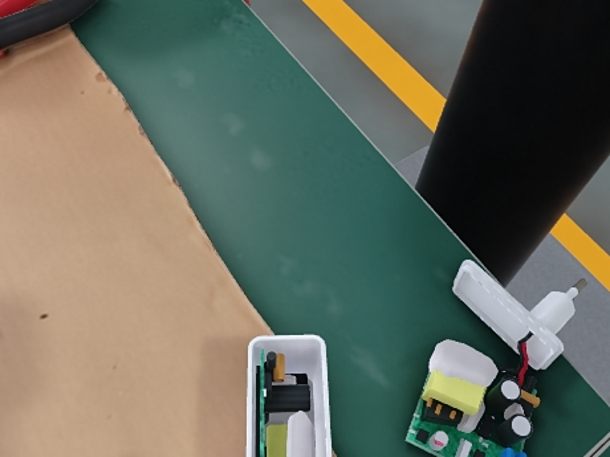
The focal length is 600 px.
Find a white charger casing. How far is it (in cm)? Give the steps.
Location: (277, 440)
Edge pixels: (246, 428), (329, 428)
Size in pixels = 329 − 246 = 83 px
Real size ≈ 3.0 cm
Depth = focal length × real size ÷ size in pixels = 600 × 3.0 ÷ 83 = 21.7 cm
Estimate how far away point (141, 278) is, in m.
0.30
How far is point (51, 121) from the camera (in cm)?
35.5
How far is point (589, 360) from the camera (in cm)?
83.5
